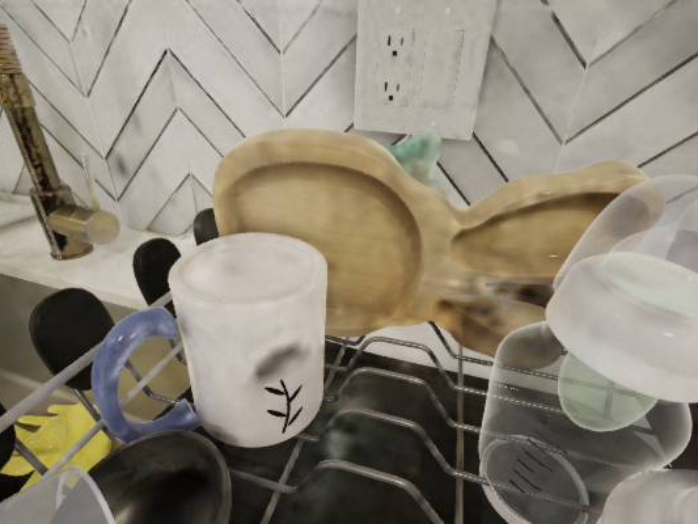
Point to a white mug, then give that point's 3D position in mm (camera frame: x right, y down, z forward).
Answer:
(267, 316), at (-37, 25, 168)

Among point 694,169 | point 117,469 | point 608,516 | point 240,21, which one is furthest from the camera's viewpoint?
point 240,21

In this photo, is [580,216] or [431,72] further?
[431,72]

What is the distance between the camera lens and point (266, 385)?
0.187 meters

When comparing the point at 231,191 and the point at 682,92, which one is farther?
the point at 682,92

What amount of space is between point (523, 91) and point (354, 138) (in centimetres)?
24.2

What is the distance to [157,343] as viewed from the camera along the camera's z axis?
0.457 metres

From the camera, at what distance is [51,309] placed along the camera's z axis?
0.185 metres

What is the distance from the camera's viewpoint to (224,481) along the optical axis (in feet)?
0.523

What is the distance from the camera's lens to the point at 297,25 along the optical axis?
0.378 metres

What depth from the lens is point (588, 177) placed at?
173 millimetres

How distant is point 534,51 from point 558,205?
21.0 cm

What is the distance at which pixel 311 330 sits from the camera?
19.0cm

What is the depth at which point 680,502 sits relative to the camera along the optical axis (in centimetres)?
9.6

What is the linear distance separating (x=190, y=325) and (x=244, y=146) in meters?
0.092

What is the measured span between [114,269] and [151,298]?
0.306 meters

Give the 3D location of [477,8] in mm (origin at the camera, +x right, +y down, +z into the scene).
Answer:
(114, -224, 317)

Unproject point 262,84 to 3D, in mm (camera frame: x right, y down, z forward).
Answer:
(-98, -203, 418)
